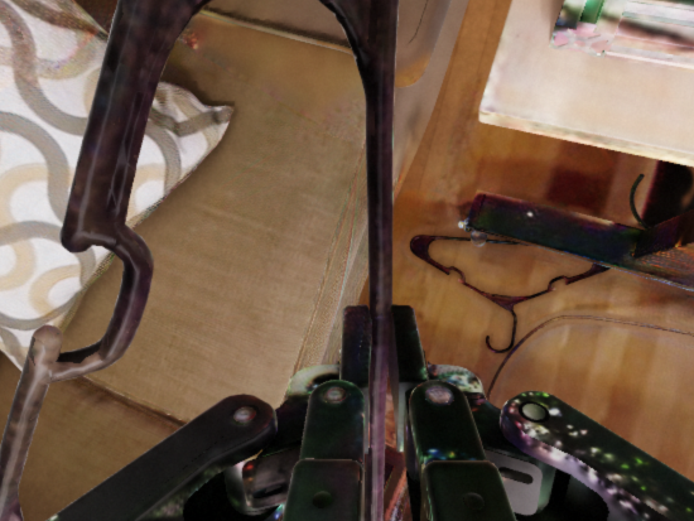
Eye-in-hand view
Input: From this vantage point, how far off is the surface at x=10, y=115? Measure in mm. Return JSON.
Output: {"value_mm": 575}
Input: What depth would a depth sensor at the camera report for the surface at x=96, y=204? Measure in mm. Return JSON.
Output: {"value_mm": 110}
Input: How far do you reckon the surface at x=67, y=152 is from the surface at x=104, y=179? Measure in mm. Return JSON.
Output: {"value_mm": 570}
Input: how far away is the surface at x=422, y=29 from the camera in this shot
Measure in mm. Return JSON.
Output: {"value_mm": 696}
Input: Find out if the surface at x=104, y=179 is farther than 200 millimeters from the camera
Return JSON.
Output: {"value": false}
